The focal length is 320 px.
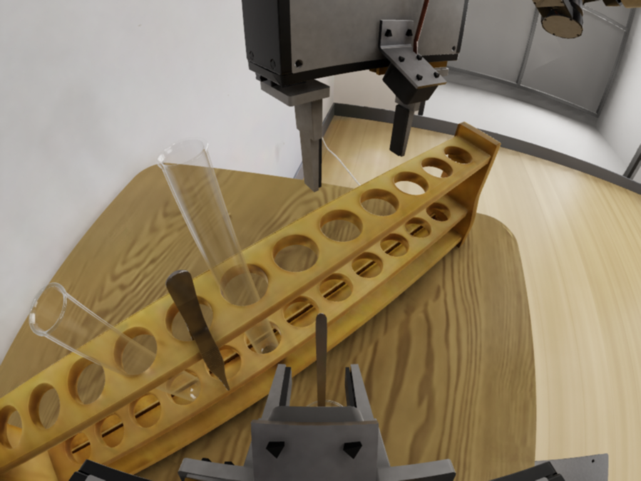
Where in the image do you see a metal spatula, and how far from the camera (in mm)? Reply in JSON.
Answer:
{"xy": [320, 335], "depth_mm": 182}

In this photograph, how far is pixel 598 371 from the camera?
0.880 m

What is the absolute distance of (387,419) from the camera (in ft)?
0.770

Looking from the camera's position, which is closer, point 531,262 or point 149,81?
point 149,81

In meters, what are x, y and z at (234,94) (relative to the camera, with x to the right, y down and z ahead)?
(-0.232, -0.394, 0.768)

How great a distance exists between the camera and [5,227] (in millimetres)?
249

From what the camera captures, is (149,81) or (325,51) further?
(149,81)

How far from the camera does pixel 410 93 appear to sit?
157 mm

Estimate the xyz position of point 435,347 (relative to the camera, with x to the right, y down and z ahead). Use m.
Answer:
(0.111, 0.103, 0.278)

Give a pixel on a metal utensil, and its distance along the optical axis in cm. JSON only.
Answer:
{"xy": [188, 310], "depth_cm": 12.1}

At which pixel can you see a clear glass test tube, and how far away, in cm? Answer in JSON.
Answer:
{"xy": [109, 348], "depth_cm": 10.9}

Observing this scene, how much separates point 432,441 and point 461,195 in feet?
0.818

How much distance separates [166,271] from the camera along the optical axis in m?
0.337

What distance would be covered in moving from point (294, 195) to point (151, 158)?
1.024 ft

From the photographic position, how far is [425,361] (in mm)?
270

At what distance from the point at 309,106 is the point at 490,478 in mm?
323

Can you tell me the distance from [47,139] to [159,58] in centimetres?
26.8

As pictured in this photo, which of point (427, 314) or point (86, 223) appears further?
point (86, 223)

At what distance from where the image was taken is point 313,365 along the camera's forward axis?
0.885 feet

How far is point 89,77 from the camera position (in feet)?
1.071
